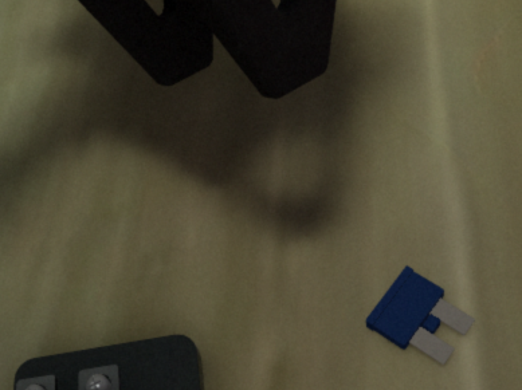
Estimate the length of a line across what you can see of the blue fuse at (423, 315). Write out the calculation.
Actual size ≈ 1.8 cm
Opposite edges: (400, 348), (442, 288)
Size in the image = √((442 − 400)² + (348 − 288)²) = 73 px
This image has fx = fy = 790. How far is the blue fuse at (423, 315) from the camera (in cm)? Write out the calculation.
Depth = focal length × actual size ÷ size in the image = 790 × 1.8 ÷ 73 = 19.5 cm
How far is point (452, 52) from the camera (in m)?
0.23
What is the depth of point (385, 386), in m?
0.18
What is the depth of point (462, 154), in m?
0.21
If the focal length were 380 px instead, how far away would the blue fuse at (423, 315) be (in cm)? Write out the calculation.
Depth = focal length × actual size ÷ size in the image = 380 × 1.8 ÷ 73 = 9.4 cm
